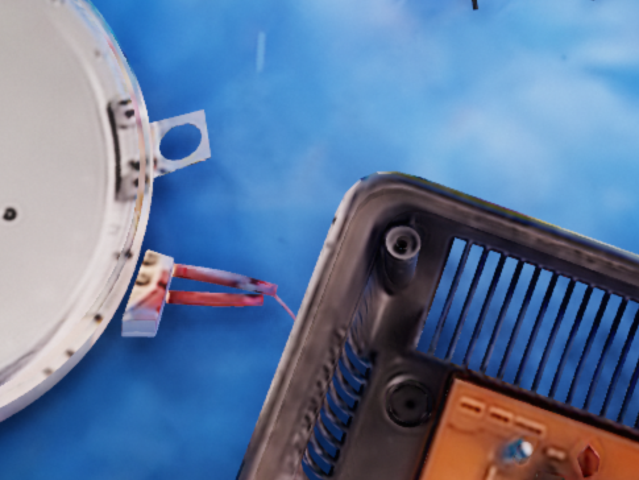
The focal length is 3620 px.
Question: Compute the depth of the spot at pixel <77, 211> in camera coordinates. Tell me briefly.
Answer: Roughly 4.0 feet from the viewpoint.

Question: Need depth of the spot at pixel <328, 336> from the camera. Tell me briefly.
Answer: Around 3.9 feet.

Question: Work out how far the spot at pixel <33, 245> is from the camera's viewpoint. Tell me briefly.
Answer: Looks like 3.9 feet.

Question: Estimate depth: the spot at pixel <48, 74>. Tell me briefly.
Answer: Maybe 4.0 feet.

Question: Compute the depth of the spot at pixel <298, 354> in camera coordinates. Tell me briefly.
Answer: Roughly 3.9 feet from the viewpoint.

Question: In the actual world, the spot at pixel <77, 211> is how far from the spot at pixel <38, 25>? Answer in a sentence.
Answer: I'd say 0.2 feet.

